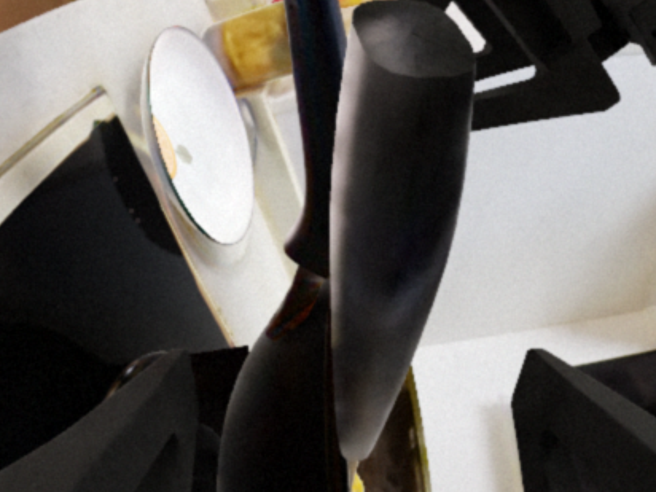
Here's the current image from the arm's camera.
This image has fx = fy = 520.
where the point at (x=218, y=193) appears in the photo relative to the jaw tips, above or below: above
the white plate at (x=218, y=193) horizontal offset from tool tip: 4.2 inches to the left
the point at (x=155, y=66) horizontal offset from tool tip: 5.6 inches to the left
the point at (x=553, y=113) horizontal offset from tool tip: 2.3 inches to the right
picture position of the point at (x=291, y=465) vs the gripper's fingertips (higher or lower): lower
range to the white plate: 19.2 inches
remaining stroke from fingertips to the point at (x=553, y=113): 2.7 inches
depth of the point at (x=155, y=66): 14.9 inches
